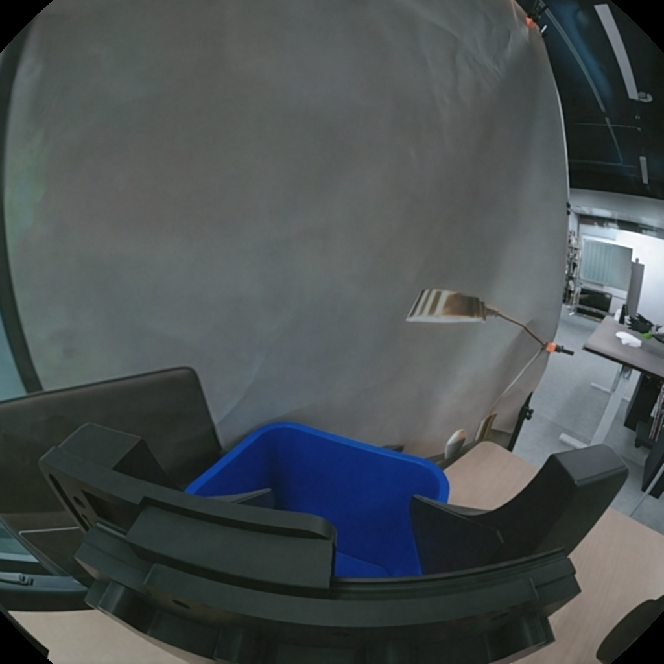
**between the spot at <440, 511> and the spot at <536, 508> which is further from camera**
the spot at <440, 511>

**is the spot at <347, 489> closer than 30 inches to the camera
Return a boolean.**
true

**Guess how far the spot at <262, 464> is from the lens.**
approximately 13.9 inches

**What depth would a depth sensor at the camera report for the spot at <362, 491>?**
approximately 13.6 inches

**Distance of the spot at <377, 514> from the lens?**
approximately 13.6 inches

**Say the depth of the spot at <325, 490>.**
approximately 14.6 inches

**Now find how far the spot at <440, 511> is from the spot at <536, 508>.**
approximately 2.3 inches

